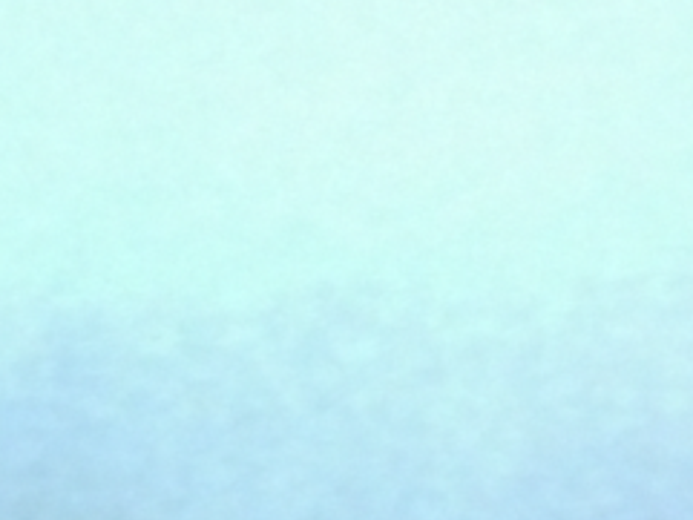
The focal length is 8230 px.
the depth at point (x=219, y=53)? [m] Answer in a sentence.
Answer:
In camera coordinates, point (x=219, y=53) has a depth of 0.791 m.
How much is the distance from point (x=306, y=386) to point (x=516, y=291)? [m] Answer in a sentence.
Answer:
The 3D distance between point (x=306, y=386) and point (x=516, y=291) comes to 0.022 m.
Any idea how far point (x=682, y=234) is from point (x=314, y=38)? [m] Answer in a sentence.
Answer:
A string stretched from point (x=682, y=234) to point (x=314, y=38) would measure 0.047 m.
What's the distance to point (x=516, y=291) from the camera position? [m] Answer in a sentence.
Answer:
Looking through the camera, point (x=516, y=291) is about 0.763 m away.
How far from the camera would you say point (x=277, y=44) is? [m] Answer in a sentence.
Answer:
The depth of point (x=277, y=44) is 0.791 m.
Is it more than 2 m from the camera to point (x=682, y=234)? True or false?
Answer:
false
